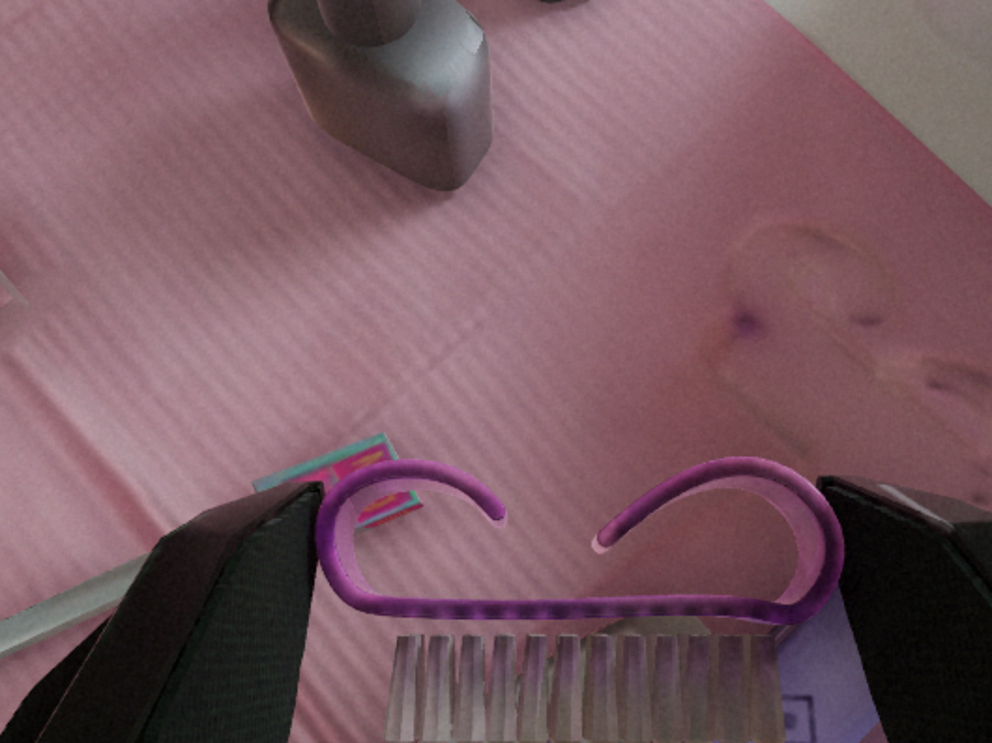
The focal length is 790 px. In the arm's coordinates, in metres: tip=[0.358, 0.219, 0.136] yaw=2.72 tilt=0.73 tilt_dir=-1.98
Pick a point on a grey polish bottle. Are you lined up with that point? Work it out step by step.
Grey polish bottle: pixel (410, 79)
Where the gripper would land, going straight down: (561, 529)
Offset right in the image ≈ -0.026 m
Offset up in the image ≈ 0.070 m
Image right, in the arm's axes = (cos(yaw), sin(yaw)) = (cos(2.72), sin(2.72)) = (-0.912, 0.409)
Image up, in the arm's axes = (-sin(yaw), cos(yaw)) = (-0.409, -0.912)
Move = offset right × image right + offset up × image up = -0.026 × (-0.912, 0.409) + 0.070 × (-0.409, -0.912) = (-0.005, -0.074) m
New position = tip + move = (0.358, 0.219) + (-0.005, -0.074) = (0.353, 0.145) m
Distance to move = √((-0.005)² + (-0.074)²) = 0.074 m
Lined up (within 0.02 m)? 0.074 ≥ 0.02, so no
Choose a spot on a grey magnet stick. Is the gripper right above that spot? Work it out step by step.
Grey magnet stick: pixel (40, 626)
Where the gripper would land, going straight down: (561, 529)
Offset right in the image ≈ -0.092 m
Offset up in the image ≈ -0.017 m
Image right, in the arm's axes = (cos(yaw), sin(yaw)) = (cos(2.72), sin(2.72)) = (-0.912, 0.409)
Image up, in the arm's axes = (-sin(yaw), cos(yaw)) = (-0.409, -0.912)
Move = offset right × image right + offset up × image up = -0.092 × (-0.912, 0.409) + (-0.017) × (-0.409, -0.912) = (0.091, -0.022) m
New position = tip + move = (0.358, 0.219) + (0.091, -0.022) = (0.449, 0.197) m
Distance to move = √(0.091² + (-0.022)²) = 0.094 m
Lined up (within 0.02 m)? 0.094 ≥ 0.02, so no
